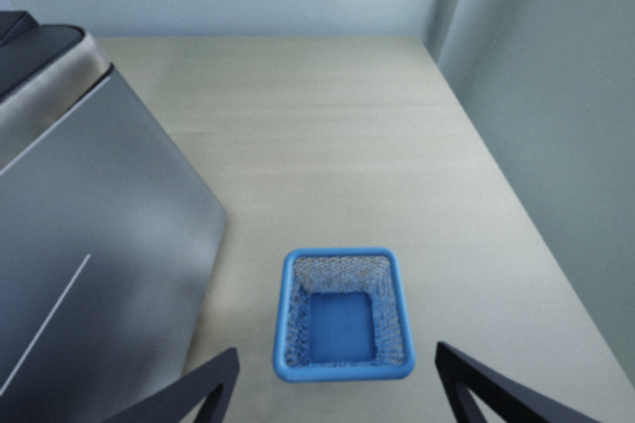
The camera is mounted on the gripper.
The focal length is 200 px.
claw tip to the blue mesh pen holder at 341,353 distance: 10.4 cm
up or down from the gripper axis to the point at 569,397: down
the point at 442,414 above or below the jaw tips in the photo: below
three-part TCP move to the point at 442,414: 9.0 cm right; 10.8 cm down; 4.3 cm forward
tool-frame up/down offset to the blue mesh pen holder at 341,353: 7.3 cm down
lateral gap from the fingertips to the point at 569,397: 20.6 cm right
